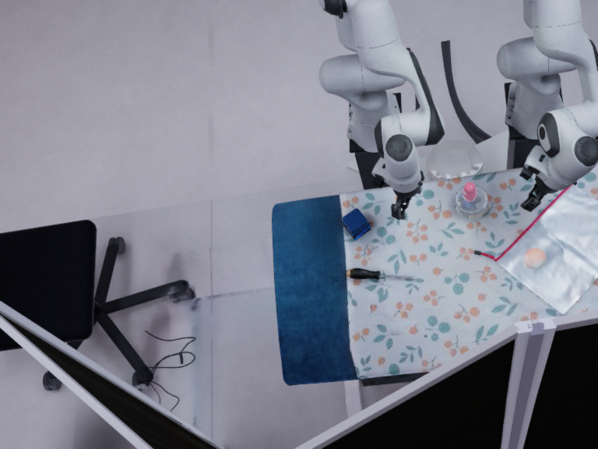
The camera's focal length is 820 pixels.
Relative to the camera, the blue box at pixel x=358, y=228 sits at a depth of 8.0 ft.
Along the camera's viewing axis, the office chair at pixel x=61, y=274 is 9.6 ft out.
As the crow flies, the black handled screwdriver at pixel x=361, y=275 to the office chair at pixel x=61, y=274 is 3.8 ft.
